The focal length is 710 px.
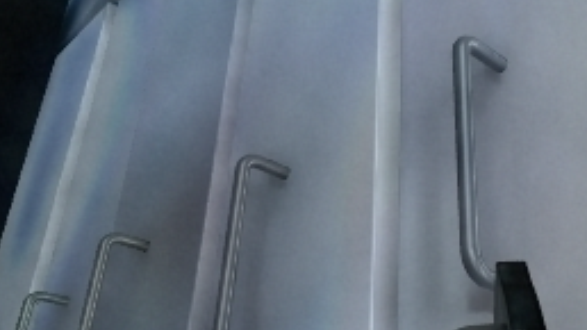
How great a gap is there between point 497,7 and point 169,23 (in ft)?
1.212

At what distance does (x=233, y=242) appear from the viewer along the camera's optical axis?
1.160 feet

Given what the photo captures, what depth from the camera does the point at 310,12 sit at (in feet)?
1.427

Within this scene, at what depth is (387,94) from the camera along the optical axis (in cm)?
35.1

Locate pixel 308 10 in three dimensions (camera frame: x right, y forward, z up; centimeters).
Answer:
(1.1, 43.9, 9.4)

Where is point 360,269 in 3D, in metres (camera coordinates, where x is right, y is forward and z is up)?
(0.030, 0.311, -0.045)

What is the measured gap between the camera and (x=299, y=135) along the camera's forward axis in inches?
15.55

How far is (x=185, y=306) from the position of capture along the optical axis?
1.380 ft

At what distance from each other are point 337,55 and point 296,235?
10.1 cm

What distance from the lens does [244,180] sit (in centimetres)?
37.0

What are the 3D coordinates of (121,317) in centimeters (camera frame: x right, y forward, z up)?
(-10.3, 48.7, -9.6)

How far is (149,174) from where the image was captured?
0.538 m

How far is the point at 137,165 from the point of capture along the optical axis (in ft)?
1.848

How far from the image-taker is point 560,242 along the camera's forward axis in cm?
23.6
